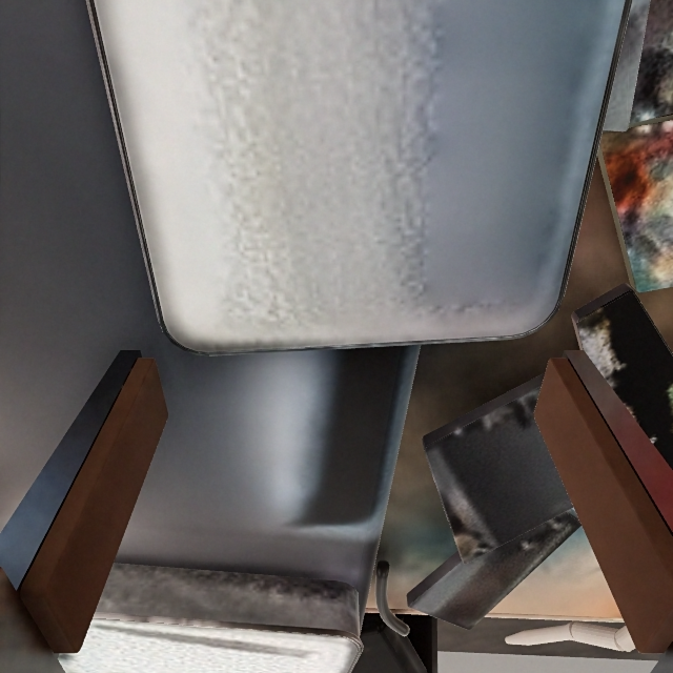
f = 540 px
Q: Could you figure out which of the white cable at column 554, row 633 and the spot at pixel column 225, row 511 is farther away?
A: the white cable at column 554, row 633
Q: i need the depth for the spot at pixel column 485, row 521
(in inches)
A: 6 in
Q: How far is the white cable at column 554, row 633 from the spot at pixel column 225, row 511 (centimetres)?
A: 19 cm
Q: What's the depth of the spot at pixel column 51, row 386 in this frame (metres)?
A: 0.11 m
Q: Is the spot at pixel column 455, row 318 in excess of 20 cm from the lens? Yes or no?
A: no
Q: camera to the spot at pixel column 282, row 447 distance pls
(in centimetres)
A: 12 cm
